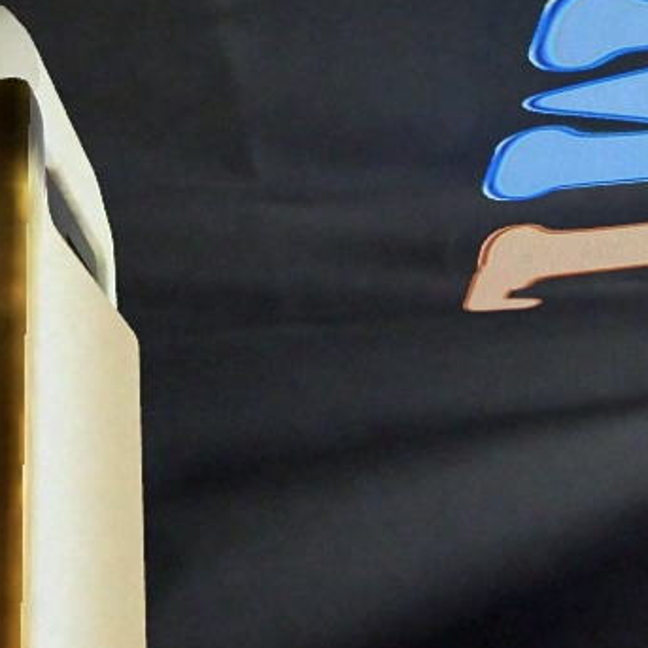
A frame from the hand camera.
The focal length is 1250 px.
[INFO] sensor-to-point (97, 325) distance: 19.5 centimetres
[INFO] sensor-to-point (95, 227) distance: 27.1 centimetres
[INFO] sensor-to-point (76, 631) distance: 16.7 centimetres
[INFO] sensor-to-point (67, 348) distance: 17.5 centimetres
